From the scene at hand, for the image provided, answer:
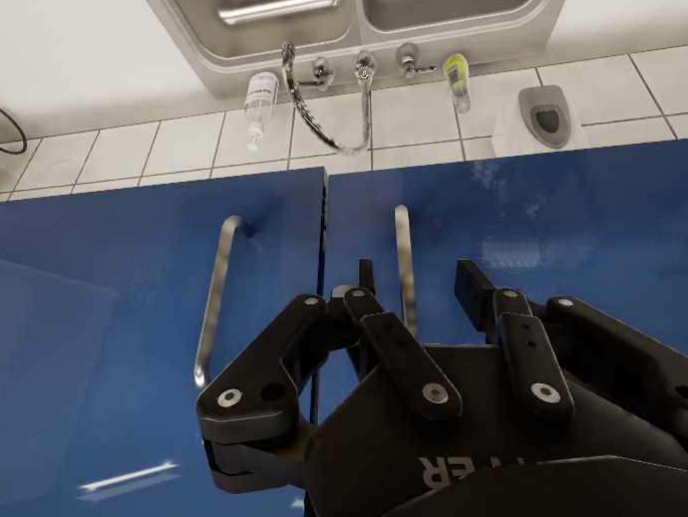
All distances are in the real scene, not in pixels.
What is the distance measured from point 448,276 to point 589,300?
2.94 inches

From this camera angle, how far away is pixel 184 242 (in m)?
0.23

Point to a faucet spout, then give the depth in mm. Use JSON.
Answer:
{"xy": [299, 100], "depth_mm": 485}

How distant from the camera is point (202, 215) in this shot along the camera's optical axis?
0.784ft

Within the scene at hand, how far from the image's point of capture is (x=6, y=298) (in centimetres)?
24.3

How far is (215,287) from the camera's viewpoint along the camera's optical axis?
176mm

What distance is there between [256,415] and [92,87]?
1.09 metres

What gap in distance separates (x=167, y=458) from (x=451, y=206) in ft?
0.73

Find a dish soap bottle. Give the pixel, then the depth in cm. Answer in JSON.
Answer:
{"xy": [451, 69], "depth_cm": 68.1}

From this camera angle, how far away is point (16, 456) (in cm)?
19.2

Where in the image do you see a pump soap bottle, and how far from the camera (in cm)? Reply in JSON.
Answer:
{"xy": [263, 82], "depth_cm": 73.4}

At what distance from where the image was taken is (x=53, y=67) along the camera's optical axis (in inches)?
30.43

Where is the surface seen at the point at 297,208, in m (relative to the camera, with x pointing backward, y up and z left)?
(-0.224, 0.037, 0.033)

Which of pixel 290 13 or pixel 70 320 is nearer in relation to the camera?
pixel 70 320

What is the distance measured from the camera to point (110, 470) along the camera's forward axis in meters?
0.18

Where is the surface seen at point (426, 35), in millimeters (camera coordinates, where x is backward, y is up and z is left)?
(-668, 498, -186)

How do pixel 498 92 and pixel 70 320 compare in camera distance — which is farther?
pixel 498 92

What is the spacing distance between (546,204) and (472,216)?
0.150 ft

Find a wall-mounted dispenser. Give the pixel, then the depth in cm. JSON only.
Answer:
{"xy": [552, 125], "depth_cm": 51.6}

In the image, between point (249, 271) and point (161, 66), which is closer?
point (249, 271)

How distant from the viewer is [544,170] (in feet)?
0.65
